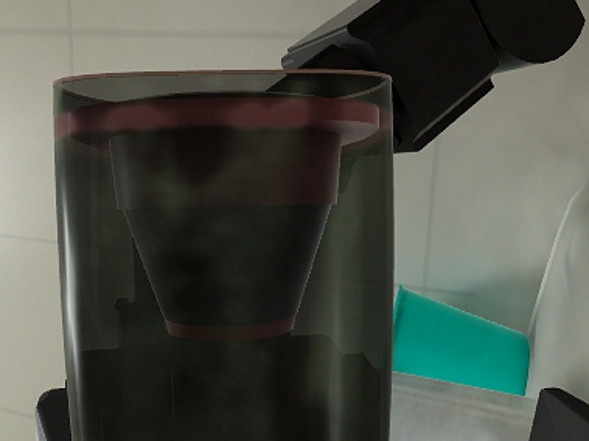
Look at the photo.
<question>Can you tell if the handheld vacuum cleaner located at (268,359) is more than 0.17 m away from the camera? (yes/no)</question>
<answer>No.</answer>
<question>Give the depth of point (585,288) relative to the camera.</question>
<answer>0.536 m.</answer>
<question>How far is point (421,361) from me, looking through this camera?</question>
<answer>0.674 m.</answer>
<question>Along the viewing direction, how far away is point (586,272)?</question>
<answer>0.546 m.</answer>
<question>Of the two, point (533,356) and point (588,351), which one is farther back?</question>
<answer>Point (533,356).</answer>
